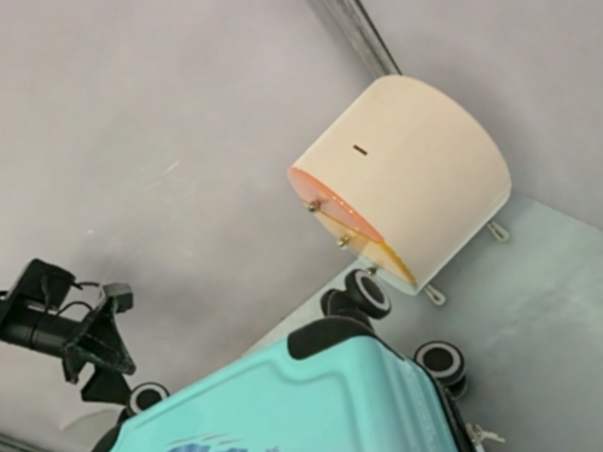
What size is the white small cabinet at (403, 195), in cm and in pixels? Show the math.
Actual size: about 22.6 cm
Edge pixels: (350, 251), (476, 120)
Size in pixels = sqrt((476 - 350)^2 + (251 - 120)^2) = 182 px
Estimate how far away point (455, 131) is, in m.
0.428
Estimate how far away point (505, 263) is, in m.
0.525
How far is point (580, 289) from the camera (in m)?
0.444
